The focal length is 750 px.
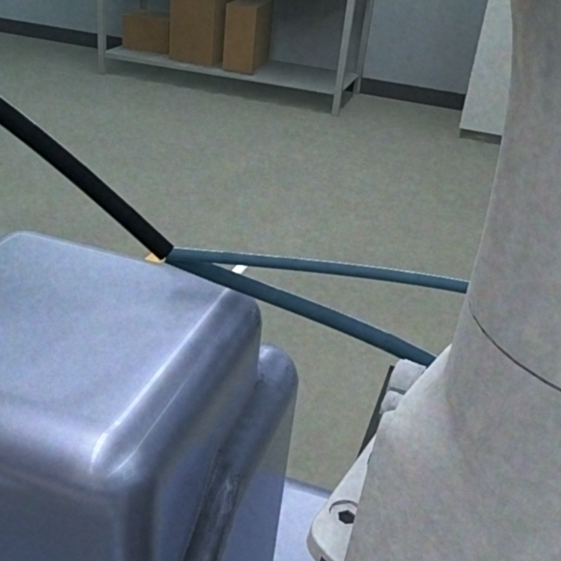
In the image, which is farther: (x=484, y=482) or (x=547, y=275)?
(x=484, y=482)

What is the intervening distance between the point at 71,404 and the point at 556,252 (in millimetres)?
251

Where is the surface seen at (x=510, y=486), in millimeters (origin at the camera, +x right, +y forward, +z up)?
(70, 233, -63)

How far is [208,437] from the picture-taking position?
1.414 ft

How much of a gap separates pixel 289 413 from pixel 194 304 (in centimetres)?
14.3

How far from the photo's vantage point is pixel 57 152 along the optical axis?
1.343 feet

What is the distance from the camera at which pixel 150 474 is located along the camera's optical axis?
1.173ft

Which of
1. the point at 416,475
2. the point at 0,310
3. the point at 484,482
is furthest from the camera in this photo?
the point at 0,310

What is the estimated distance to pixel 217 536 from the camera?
0.45 meters

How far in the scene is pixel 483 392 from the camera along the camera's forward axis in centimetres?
23.7

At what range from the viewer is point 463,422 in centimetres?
24.8

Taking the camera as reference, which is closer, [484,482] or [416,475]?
[484,482]

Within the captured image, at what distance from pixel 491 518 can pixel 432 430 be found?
0.04 meters

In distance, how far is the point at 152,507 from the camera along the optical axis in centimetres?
36.5

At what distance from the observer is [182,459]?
39.1cm

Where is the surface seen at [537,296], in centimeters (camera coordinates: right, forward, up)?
(7.1, 21.2, -0.5)

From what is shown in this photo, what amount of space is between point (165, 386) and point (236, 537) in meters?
0.14

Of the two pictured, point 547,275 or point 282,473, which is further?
point 282,473

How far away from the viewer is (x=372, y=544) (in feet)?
0.96

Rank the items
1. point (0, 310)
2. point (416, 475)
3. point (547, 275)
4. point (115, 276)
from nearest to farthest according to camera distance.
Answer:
point (547, 275) → point (416, 475) → point (0, 310) → point (115, 276)

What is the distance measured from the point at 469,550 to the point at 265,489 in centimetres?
30.5

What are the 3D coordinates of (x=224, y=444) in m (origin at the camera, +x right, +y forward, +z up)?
(-0.034, 0.462, -0.101)

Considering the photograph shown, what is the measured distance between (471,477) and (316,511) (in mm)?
626
